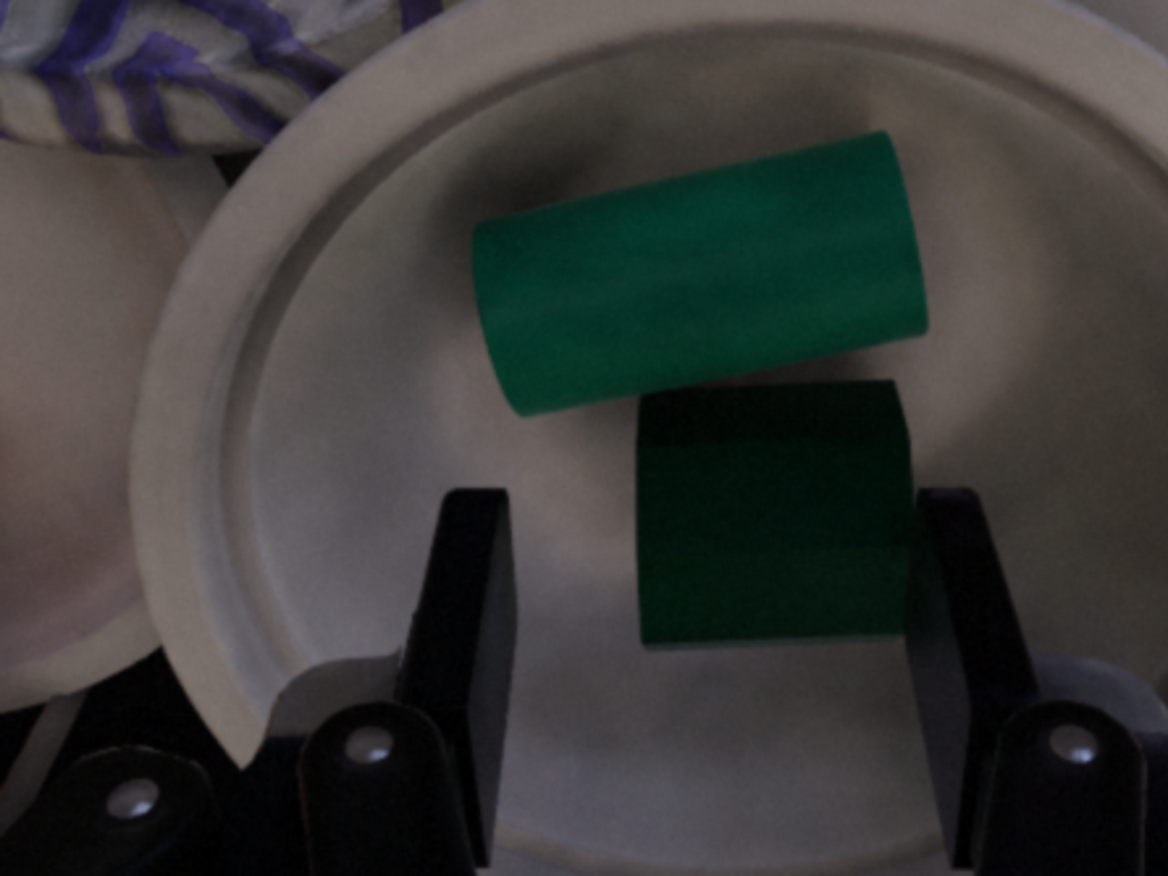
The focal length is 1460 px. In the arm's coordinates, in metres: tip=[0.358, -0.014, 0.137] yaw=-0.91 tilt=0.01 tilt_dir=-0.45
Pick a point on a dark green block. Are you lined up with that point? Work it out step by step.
Dark green block: at (725, 489)
Spot straight below the gripper: (697, 377)
Gap right in the picture ≈ 0.004 m
Gap up in the picture ≈ -0.014 m
Picture right, in the arm's axes = (cos(yaw), sin(yaw)) = (cos(-0.91), sin(-0.91)) = (0.614, -0.790)
Picture up, in the arm's axes = (-sin(yaw), cos(yaw)) = (0.790, 0.614)
Move = gap right * picture right + gap up * picture up = 0.004 * (0.614, -0.790) + (-0.014) * (0.790, 0.614) = (-0.009, -0.012) m
Goal = tip + move = (0.358, -0.014) + (-0.009, -0.012) = (0.349, -0.026) m
Distance to move = sqrt((-0.009)^2 + (-0.012)^2) = 0.015 m
Lined up (within 0.02 m)? 0.015 < 0.02, so yes
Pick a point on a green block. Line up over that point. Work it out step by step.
Green block: at (730, 297)
Spot straight below the gripper: (697, 377)
Gap right in the picture ≈ 0.004 m
Gap up in the picture ≈ 0.013 m
Picture right, in the arm's axes = (cos(yaw), sin(yaw)) = (cos(-0.91), sin(-0.91)) = (0.614, -0.790)
Picture up, in the arm's axes = (-sin(yaw), cos(yaw)) = (0.790, 0.614)
Move = gap right * picture right + gap up * picture up = 0.004 * (0.614, -0.790) + 0.013 * (0.790, 0.614) = (0.013, 0.005) m
Goal = tip + move = (0.358, -0.014) + (0.013, 0.005) = (0.371, -0.009) m
Distance to move = sqrt(0.013^2 + 0.005^2) = 0.014 m
Lined up already (within 0.02 m)? 0.014 < 0.02, so yes
